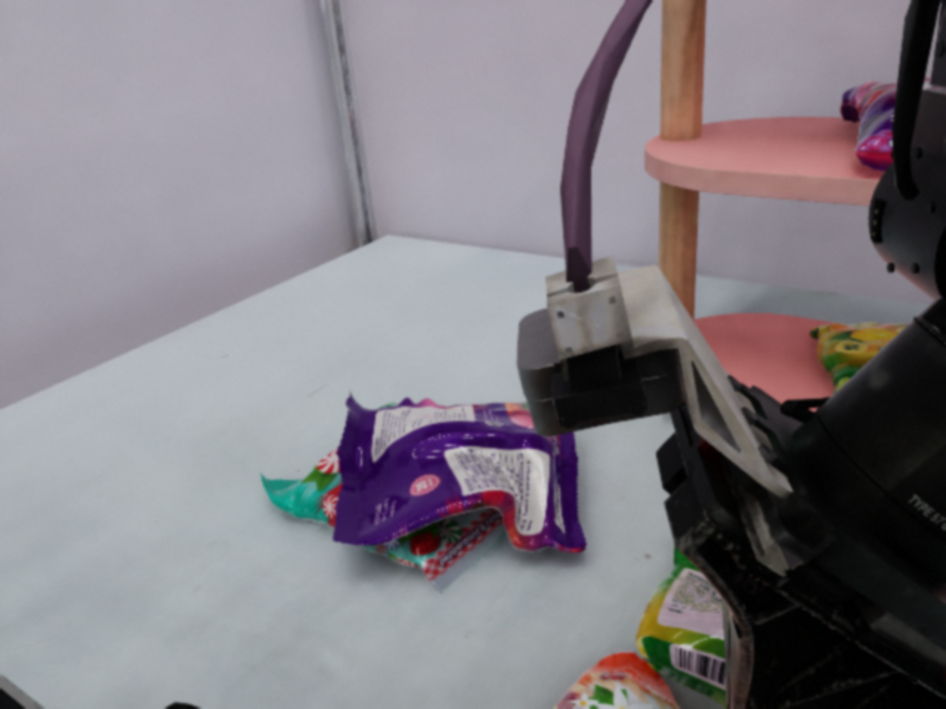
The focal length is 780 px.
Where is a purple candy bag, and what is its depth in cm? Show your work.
Pixel: (392, 463)
Edge pixels: (340, 467), (577, 479)
Apparent size = √((577 − 340)² + (479 − 467)²) = 237 px
True size ≈ 15.1 cm
Depth = focal length × true size / apparent size = 780 × 15.1 / 237 = 49.7 cm
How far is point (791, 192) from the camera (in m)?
0.453
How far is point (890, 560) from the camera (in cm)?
19.5
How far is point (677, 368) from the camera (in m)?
0.210
